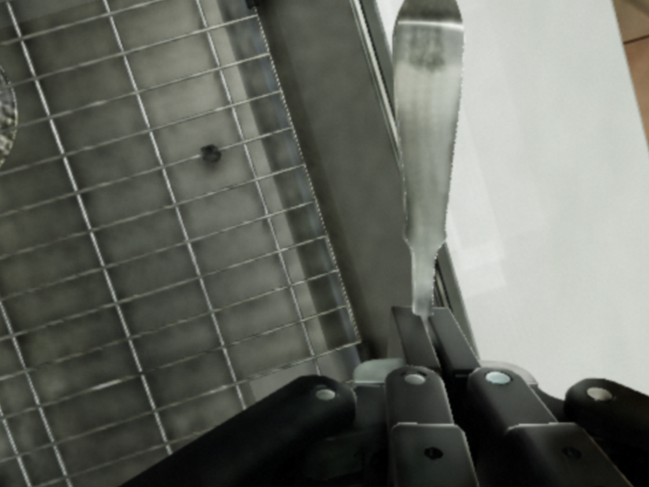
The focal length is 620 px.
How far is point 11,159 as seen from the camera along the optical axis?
46.2 cm

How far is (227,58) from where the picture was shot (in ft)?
1.50

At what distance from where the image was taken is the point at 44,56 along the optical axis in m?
0.46

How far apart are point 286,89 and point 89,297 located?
21.1 centimetres

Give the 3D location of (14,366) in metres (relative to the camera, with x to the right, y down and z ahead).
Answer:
(-0.228, 0.091, 0.469)

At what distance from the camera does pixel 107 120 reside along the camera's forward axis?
1.510 ft

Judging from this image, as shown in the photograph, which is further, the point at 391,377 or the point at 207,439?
the point at 391,377

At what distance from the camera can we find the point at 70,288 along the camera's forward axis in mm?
469

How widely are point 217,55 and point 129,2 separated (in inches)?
3.10

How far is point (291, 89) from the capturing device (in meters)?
0.44

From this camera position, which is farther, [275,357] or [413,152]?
[275,357]

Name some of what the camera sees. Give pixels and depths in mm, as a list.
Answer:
- sink grid (209, 157): 439 mm

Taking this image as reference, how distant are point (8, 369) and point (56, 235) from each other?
10.5cm

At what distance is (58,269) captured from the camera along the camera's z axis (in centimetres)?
46.7

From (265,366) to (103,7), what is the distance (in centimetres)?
28.8

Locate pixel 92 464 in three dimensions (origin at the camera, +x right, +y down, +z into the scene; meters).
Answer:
(-0.174, 0.166, 0.476)

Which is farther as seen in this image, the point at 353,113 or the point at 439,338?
the point at 353,113

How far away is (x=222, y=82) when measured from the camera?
439 mm
